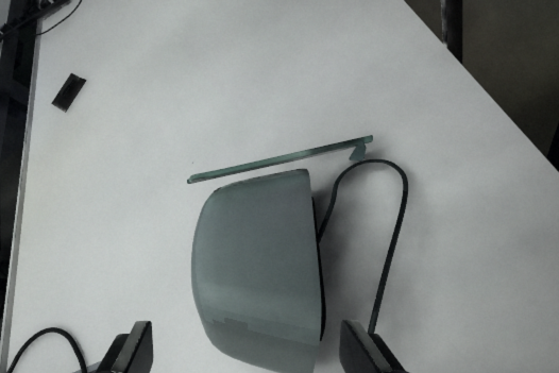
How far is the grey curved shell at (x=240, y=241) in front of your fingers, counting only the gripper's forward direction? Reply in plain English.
9.4 cm from the fingertips.
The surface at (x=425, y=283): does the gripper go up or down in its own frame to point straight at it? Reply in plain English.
Move down.
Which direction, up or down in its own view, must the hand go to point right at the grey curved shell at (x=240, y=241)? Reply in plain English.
That's a move up.
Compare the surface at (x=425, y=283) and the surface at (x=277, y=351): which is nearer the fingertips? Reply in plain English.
The surface at (x=277, y=351) is nearest.
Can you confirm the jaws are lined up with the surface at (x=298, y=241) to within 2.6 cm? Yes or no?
No
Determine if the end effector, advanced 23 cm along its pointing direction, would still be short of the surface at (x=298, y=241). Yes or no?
No
